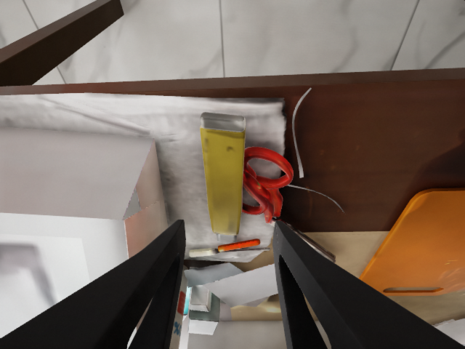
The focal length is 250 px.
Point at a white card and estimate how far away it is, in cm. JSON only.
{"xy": [254, 281], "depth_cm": 31.2}
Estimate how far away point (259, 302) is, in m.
0.40
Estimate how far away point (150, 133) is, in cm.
18.1
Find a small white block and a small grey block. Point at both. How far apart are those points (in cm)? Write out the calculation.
Small white block: at (201, 303), depth ≈ 31.9 cm
Small grey block: at (195, 325), depth ≈ 34.4 cm
Offset in the image plane ≈ 4.4 cm
Depth offset = 34.4 - 31.9 = 2.5 cm
Total distance = √(offset in the image plane² + depth offset²) = √(4.4² + 2.5²) = 5.1 cm
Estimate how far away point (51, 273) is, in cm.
14.6
